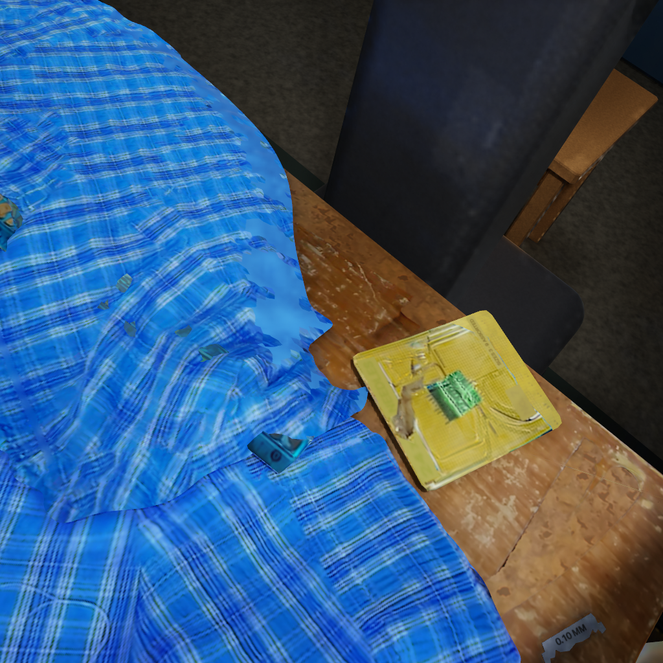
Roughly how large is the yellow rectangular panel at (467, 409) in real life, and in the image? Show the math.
Real size ≈ 10.0 cm
Endpoints: (423, 331), (495, 459)
Apparent size = √((495 - 423)² + (459 - 331)²) = 147 px
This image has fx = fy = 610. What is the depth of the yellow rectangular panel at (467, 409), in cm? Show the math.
Distance from the camera = focal length · real size / apparent size = 610 · 10.0 / 147 = 41.5 cm
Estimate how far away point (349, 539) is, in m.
0.33
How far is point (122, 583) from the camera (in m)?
0.31
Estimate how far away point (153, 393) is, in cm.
35.0
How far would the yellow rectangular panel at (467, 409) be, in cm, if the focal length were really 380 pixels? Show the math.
Distance from the camera = focal length · real size / apparent size = 380 · 10.0 / 147 = 25.9 cm
